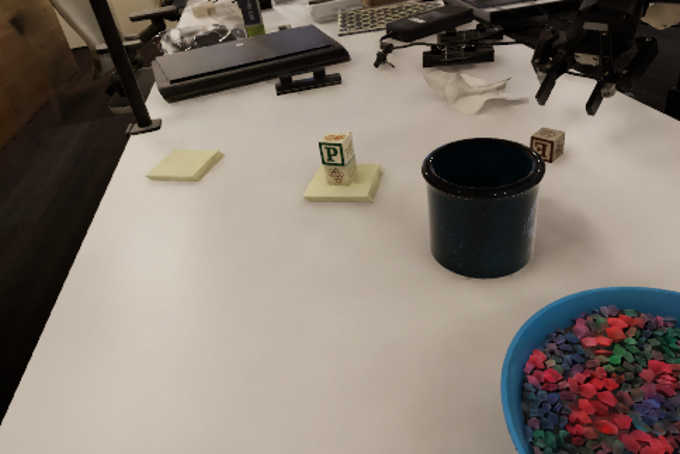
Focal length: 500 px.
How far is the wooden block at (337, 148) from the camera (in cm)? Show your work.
Real span ≈ 4.1 cm
Endpoints: (319, 148), (353, 148)
Span in pixels = 353 - 319 = 34 px
Distance = focal length × real span / span in pixels = 500 × 4.1 / 34 = 60.3 cm
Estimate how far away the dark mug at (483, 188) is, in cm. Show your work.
Real span ≈ 13.1 cm
Endpoints: (483, 138), (483, 278)
Span in pixels = 278 - 138 = 140 px
Distance = focal length × real span / span in pixels = 500 × 13.1 / 140 = 46.8 cm
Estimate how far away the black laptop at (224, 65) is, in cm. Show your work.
Real span ≈ 38.3 cm
Endpoints: (156, 81), (337, 41)
Span in pixels = √((337 - 156)² + (81 - 41)²) = 185 px
Distance = focal length × real span / span in pixels = 500 × 38.3 / 185 = 103.5 cm
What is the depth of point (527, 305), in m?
0.418
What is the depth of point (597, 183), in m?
0.558
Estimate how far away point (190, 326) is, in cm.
44.8
